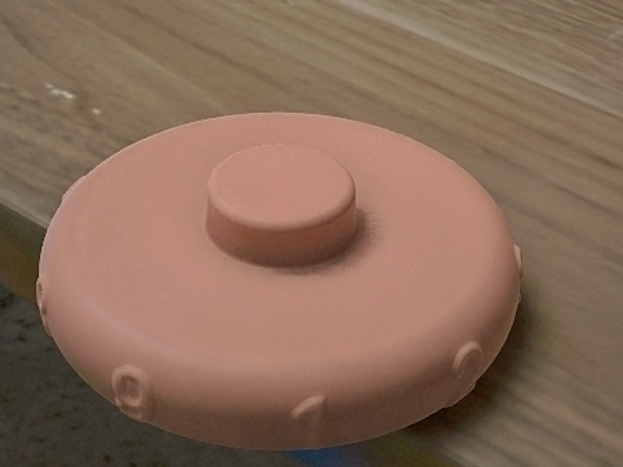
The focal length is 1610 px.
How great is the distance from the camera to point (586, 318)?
0.958ft

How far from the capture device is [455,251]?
278 mm

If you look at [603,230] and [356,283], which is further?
[603,230]

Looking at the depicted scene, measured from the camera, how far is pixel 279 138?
0.31 metres

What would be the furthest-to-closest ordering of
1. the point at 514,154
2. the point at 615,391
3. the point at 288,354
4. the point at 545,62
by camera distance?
the point at 545,62, the point at 514,154, the point at 615,391, the point at 288,354

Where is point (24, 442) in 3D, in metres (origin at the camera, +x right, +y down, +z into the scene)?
(-0.268, 0.195, 1.502)

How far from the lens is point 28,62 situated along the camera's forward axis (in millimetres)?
362

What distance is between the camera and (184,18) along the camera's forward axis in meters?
0.38

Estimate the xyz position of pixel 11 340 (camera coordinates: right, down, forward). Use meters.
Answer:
(-0.303, 0.108, 1.620)

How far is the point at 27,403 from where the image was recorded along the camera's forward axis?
154.5cm

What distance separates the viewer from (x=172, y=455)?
1.49 meters

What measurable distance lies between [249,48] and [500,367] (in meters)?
0.12

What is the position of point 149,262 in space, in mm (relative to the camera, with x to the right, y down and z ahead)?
(-28, 5, 274)

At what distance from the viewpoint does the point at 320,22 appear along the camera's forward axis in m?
0.38

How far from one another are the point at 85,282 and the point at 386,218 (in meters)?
0.06

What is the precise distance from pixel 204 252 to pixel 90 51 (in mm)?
106

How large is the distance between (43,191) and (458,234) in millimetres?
89

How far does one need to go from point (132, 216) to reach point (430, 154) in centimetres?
5.9

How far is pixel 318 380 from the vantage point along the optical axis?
25.3cm

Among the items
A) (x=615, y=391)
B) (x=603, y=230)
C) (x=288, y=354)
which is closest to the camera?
(x=288, y=354)

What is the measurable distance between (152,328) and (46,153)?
0.274 feet

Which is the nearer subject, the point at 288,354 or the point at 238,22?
the point at 288,354

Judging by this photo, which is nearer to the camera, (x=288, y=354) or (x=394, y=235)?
(x=288, y=354)
